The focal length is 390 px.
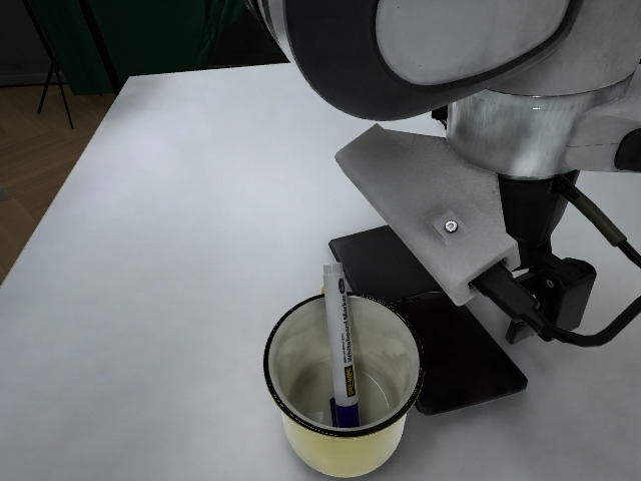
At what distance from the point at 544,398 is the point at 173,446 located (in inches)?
11.03

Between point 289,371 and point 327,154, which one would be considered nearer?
point 289,371

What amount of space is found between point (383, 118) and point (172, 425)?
0.270 m

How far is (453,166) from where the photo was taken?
0.736 ft

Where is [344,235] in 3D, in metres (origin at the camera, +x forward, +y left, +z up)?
(0.443, -0.027, 0.005)

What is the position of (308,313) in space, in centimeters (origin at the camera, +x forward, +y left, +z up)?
(26.7, 0.8, -5.0)

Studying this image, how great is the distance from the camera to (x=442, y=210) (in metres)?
0.197

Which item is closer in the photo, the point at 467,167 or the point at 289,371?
the point at 467,167

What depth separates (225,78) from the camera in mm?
806

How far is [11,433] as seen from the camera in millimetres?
296

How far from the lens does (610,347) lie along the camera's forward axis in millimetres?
329

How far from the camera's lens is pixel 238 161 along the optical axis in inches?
22.34

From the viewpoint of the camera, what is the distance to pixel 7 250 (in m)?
1.515

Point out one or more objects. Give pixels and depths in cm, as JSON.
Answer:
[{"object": "white marker", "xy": [337, 286], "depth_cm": 25.5}]

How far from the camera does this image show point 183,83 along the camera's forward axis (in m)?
0.795

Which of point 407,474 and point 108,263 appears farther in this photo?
point 108,263

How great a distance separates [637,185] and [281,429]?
1.682 ft

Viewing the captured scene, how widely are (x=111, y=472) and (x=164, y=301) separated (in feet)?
0.495
